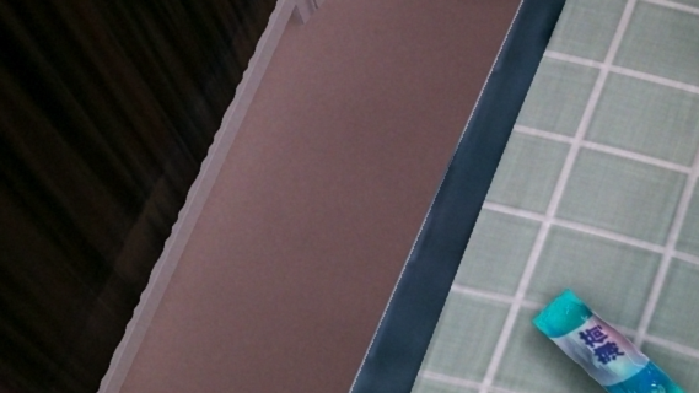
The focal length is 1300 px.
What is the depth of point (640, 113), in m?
0.557
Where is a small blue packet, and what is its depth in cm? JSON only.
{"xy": [590, 334], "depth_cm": 49.8}
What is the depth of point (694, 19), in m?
0.573
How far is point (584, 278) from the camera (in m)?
0.529
